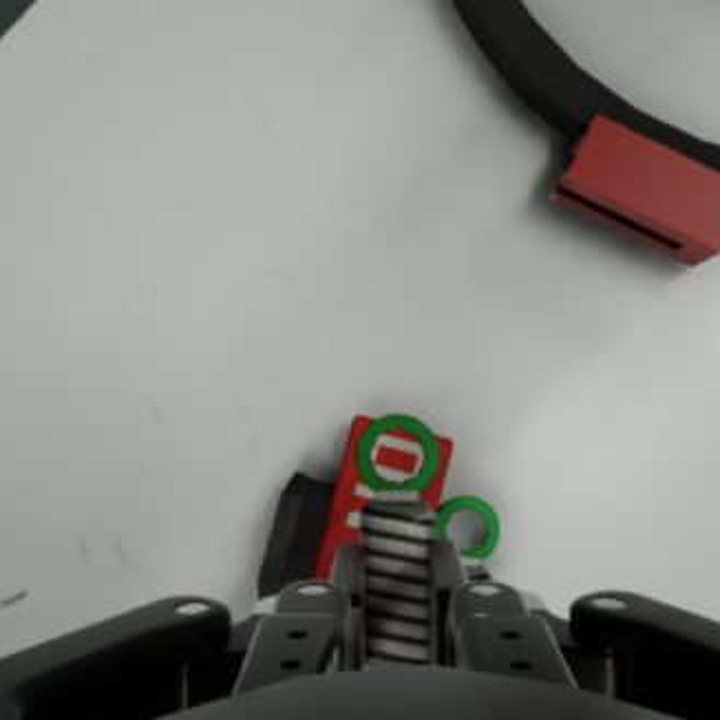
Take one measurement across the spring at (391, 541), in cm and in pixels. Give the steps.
Real span ~ 1.5 cm
Opposite edges: (360, 541), (434, 541)
Span in pixels = 434 - 360 = 74 px
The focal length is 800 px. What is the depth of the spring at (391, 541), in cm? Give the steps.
Distance from the camera = focal length * real span / span in pixels = 800 * 1.5 / 74 = 16.2 cm
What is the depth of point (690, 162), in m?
0.215
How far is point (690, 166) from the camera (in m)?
0.215
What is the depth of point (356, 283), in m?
0.232
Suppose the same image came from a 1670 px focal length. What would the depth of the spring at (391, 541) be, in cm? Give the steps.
Distance from the camera = focal length * real span / span in pixels = 1670 * 1.5 / 74 = 33.9 cm
